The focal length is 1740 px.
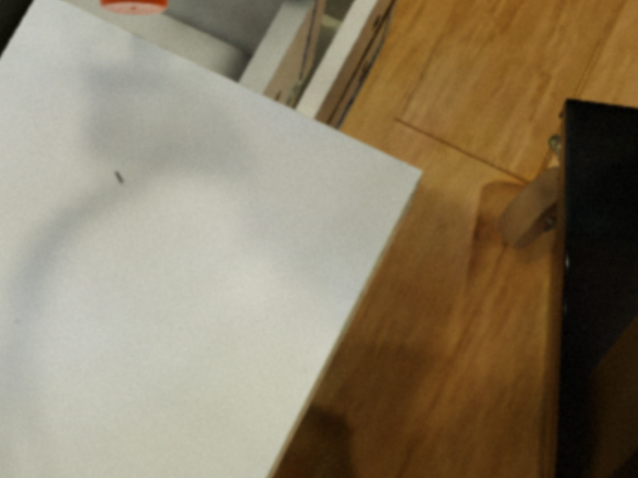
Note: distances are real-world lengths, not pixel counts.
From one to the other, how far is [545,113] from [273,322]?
944mm

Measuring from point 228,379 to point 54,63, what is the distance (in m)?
0.152

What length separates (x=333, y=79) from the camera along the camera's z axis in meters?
1.040

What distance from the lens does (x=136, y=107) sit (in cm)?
70.4

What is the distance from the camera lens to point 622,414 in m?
1.183

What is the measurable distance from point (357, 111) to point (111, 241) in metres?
0.893

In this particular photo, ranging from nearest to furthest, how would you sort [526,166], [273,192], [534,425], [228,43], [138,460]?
[138,460], [273,192], [228,43], [534,425], [526,166]

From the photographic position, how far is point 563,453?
1281mm

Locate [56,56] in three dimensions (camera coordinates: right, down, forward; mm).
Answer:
(-107, -75, 710)

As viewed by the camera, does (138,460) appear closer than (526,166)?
Yes

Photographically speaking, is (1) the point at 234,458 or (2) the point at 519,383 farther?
(2) the point at 519,383

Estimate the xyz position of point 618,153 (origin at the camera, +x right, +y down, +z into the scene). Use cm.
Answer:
(24.2, -6.9, 140.6)

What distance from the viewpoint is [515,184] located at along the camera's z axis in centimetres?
154.4

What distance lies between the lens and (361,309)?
1478 millimetres

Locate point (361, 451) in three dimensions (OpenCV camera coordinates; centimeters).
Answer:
(3.5, 17.3, 142.6)

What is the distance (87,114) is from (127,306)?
84mm

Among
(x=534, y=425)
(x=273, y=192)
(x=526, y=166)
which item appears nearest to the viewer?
(x=273, y=192)

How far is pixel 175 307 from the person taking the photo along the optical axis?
670 mm

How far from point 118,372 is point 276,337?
2.44 inches

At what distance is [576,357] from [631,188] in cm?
15.9

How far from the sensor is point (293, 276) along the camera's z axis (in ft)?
2.235

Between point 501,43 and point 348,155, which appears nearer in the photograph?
point 348,155

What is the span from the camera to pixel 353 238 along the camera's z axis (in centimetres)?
69.1
